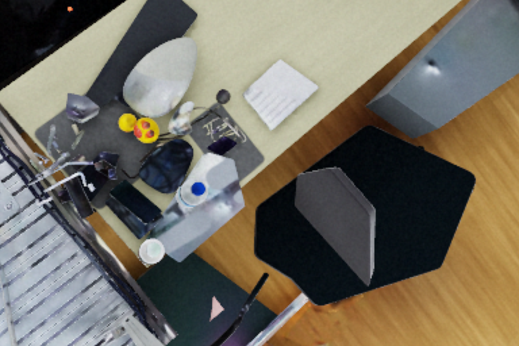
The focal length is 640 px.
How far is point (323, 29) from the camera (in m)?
1.76
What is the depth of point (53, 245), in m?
1.52
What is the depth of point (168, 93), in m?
1.59
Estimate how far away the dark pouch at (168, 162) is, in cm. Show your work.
True size ≈ 14.4 cm
Endpoints: (152, 187), (183, 140)
Size in the image = √((183 − 152)² + (187 − 140)²) = 56 px
Depth = focal length × true size / size in the image = 640 × 14.4 / 56 = 164.6 cm
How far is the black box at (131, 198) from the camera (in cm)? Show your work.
True size ≈ 11.8 cm
Endpoints: (116, 186), (154, 217)
Size in the image = √((154 − 116)² + (217 − 186)²) = 49 px
Depth = focal length × true size / size in the image = 640 × 11.8 / 49 = 154.1 cm
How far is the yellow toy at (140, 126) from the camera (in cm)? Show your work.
True size ≈ 10.3 cm
Endpoints: (121, 115), (157, 137)
Size in the image = √((157 − 121)² + (137 − 115)²) = 42 px
Depth = focal length × true size / size in the image = 640 × 10.3 / 42 = 157.0 cm
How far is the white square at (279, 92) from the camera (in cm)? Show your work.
True size ≈ 12.4 cm
Endpoints: (263, 74), (294, 109)
Size in the image = √((294 − 263)² + (109 − 74)²) = 47 px
Depth = focal length × true size / size in the image = 640 × 12.4 / 47 = 168.9 cm
